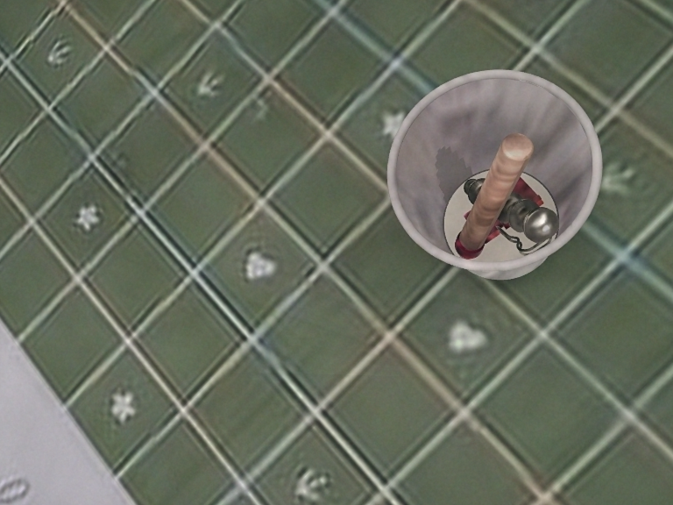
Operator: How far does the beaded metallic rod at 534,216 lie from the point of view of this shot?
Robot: I'd estimate 0.245 metres.
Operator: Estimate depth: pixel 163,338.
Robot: The camera is 0.360 metres from pixel 163,338.
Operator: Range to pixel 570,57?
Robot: It's 0.334 metres away.
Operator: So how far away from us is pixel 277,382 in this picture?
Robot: 0.339 metres, roughly.
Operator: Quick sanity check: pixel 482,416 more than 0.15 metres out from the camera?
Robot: Yes.
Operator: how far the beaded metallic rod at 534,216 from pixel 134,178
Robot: The distance is about 0.229 metres.
